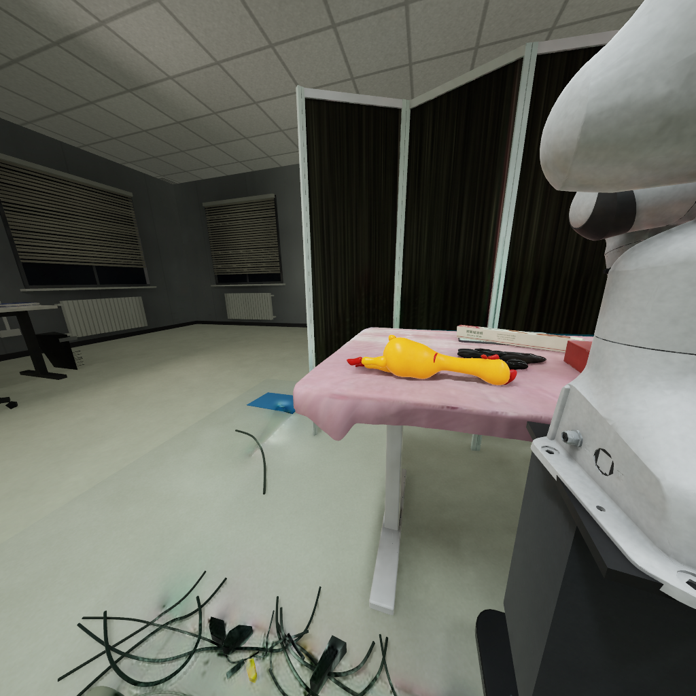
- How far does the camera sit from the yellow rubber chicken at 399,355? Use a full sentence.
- The scene depth at the yellow rubber chicken at 399,355 is 529 mm.
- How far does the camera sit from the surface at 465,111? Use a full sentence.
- The scene depth at the surface at 465,111 is 1103 mm.
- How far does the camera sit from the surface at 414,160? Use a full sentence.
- The scene depth at the surface at 414,160 is 1271 mm.
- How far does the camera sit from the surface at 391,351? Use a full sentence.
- The scene depth at the surface at 391,351 is 540 mm.
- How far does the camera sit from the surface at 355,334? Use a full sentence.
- The scene depth at the surface at 355,334 is 1459 mm.
